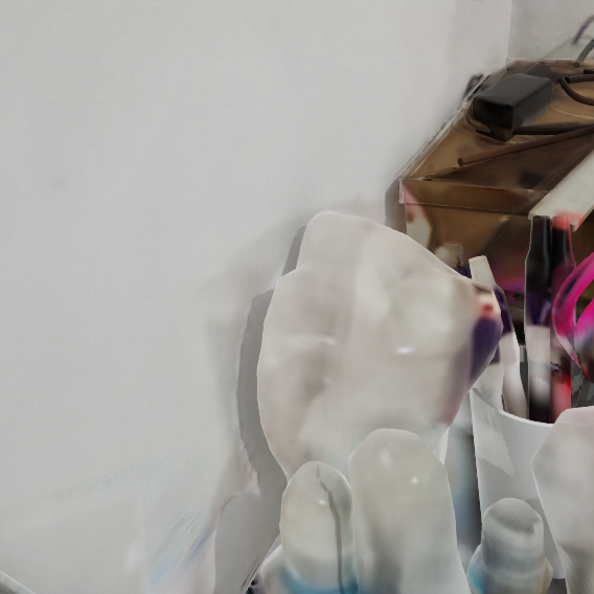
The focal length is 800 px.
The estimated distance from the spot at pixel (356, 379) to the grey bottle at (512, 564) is 3.5 inches.
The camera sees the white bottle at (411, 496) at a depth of 10.5 inches.
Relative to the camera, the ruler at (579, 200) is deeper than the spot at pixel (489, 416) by 2.5 inches.
